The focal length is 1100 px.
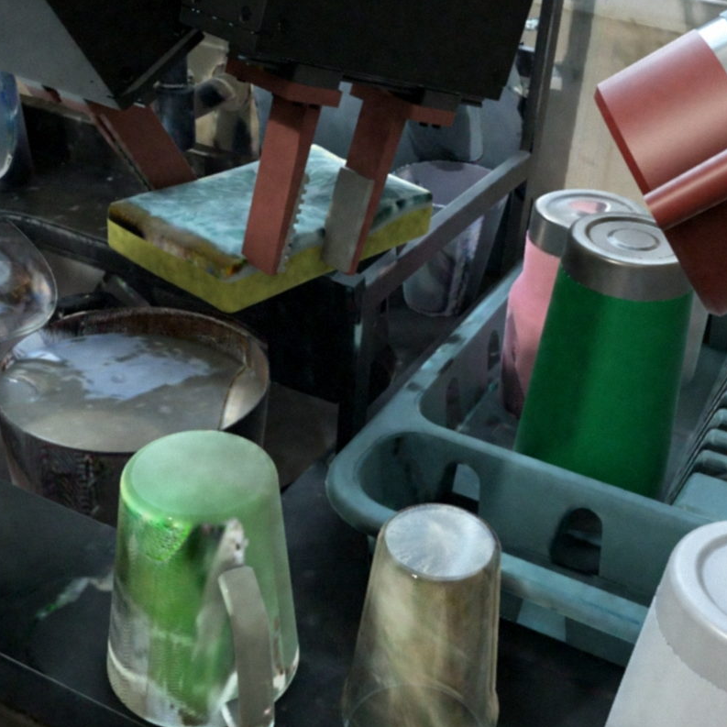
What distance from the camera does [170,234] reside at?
45.1 centimetres

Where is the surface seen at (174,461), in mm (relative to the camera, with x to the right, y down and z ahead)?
(-84, 44, 492)

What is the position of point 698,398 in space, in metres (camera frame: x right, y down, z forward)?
(0.231, 0.024, 0.757)

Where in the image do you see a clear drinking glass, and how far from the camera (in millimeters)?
[405,655], 445 millimeters

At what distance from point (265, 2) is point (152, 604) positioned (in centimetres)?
26.1

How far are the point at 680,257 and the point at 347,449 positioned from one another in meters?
0.38

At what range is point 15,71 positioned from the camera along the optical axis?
45.1 centimetres

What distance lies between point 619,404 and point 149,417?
35.3 cm

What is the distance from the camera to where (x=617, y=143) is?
0.24 meters

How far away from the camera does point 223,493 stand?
1.558 ft

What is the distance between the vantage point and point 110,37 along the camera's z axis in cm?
38.3

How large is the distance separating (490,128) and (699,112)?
607 millimetres

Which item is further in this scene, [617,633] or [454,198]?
[454,198]

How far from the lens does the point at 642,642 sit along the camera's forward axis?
38.9cm

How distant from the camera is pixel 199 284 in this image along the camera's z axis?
0.45m

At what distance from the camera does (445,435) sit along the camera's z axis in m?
0.61

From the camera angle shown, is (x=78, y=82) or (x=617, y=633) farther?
(x=617, y=633)

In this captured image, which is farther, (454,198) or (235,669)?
(454,198)
